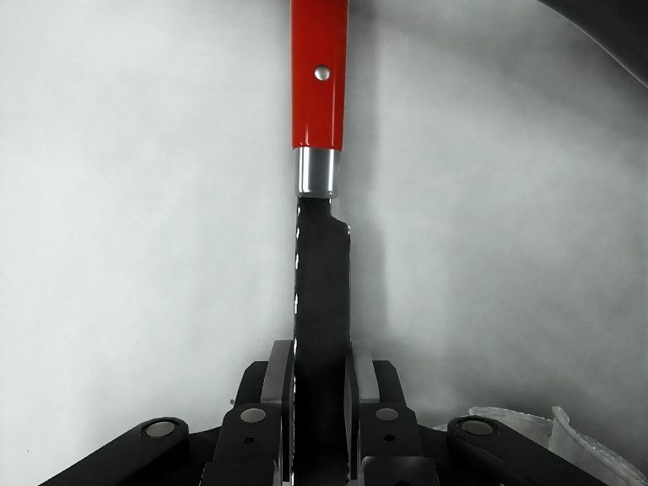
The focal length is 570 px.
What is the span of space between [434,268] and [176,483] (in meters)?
0.100

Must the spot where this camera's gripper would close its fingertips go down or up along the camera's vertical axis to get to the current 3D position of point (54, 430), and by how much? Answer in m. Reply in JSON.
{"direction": "down", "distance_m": 0.021}

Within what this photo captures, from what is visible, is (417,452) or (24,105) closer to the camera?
(417,452)

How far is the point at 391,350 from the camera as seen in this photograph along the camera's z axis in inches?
7.04

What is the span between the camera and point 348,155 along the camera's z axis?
17.8 centimetres

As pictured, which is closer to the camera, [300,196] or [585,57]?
[300,196]

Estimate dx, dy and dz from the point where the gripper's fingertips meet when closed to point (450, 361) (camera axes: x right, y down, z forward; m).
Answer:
(0.040, 0.000, 0.012)

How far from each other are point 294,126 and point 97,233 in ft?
0.238

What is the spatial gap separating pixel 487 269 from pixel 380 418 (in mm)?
77

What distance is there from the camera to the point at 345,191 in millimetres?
178

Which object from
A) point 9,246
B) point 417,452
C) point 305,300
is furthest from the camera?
point 9,246

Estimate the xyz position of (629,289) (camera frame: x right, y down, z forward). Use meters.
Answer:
(0.097, 0.015, 0.180)

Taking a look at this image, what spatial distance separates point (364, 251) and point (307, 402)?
51mm

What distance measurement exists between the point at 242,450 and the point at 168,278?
0.263 feet

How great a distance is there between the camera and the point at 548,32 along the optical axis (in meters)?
0.180

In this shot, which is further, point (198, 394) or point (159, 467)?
point (198, 394)

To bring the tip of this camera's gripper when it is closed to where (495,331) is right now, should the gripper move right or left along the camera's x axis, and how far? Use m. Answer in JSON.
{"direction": "right", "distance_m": 0.054}

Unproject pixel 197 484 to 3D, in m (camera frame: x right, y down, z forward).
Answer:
(-0.025, 0.048, 0.114)

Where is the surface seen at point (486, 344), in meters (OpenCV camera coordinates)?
(0.051, 0.032, 0.179)

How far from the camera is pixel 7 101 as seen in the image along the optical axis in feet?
0.579

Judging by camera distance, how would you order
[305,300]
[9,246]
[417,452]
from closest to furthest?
1. [417,452]
2. [305,300]
3. [9,246]

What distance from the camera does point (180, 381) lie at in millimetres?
177

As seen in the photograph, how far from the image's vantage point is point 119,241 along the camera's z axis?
177mm

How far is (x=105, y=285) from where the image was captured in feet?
0.580

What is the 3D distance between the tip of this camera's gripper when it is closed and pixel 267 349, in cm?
2.1

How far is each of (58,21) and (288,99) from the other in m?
0.075

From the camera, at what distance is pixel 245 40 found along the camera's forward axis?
0.583ft
